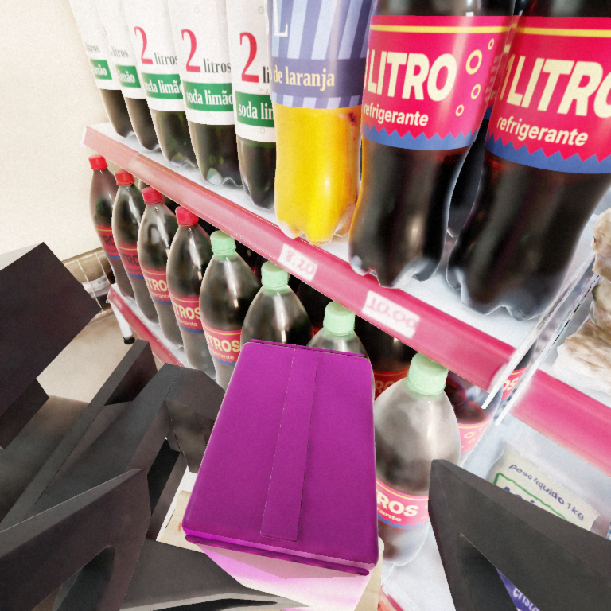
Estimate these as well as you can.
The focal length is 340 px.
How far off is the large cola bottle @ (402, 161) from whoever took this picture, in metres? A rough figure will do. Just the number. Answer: 0.23
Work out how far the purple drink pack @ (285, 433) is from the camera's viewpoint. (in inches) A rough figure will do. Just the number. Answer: 3
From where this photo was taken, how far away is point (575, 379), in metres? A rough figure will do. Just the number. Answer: 0.21
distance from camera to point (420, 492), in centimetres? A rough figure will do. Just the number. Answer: 31
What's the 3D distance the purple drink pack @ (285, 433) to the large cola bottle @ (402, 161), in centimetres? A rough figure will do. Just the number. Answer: 20
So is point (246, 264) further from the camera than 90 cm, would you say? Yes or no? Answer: no
